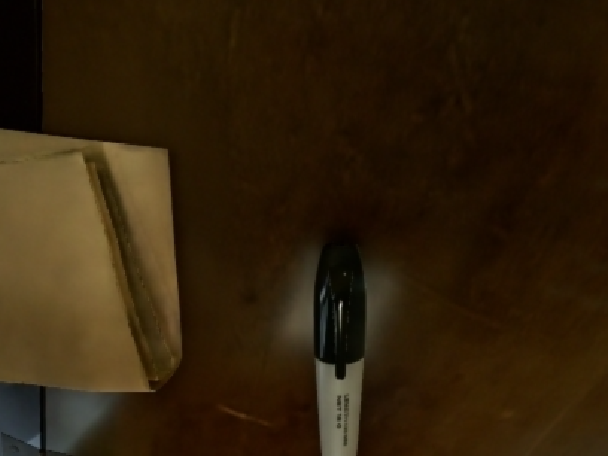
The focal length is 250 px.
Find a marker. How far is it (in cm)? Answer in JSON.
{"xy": [343, 446], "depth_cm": 12.2}
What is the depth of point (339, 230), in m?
0.105
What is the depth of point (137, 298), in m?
0.106
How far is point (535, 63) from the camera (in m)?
0.087
